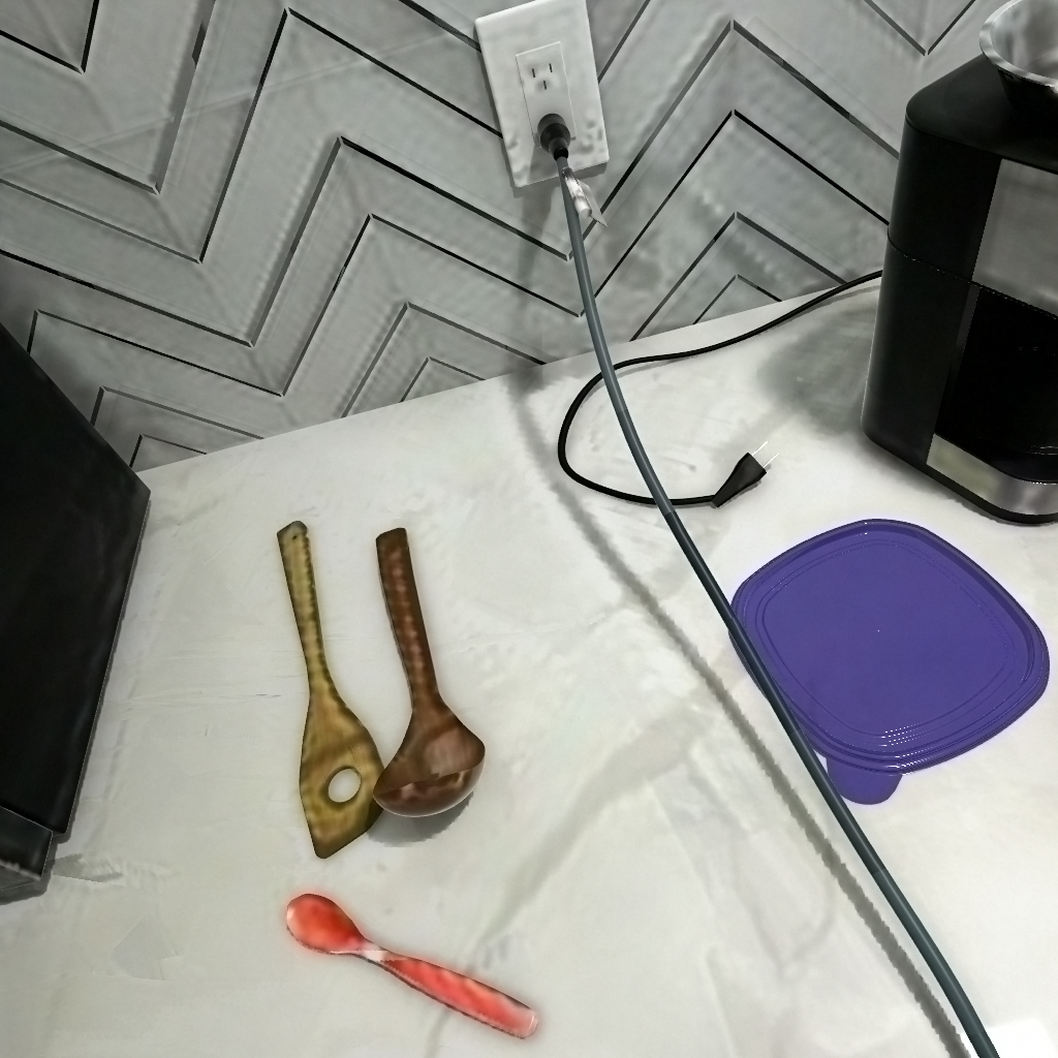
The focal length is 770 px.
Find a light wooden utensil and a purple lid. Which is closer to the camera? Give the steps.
Light wooden utensil: at (323, 736), depth ≈ 54.1 cm
Purple lid: at (957, 633), depth ≈ 48.8 cm
Comparison: 48.8 < 54.1
Answer: purple lid
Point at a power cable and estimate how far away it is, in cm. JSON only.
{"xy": [978, 1037], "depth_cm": 34.5}
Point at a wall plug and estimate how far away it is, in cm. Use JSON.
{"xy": [552, 137], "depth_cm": 55.6}
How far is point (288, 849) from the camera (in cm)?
50.2
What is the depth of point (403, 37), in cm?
53.4
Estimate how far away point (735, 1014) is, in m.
0.393
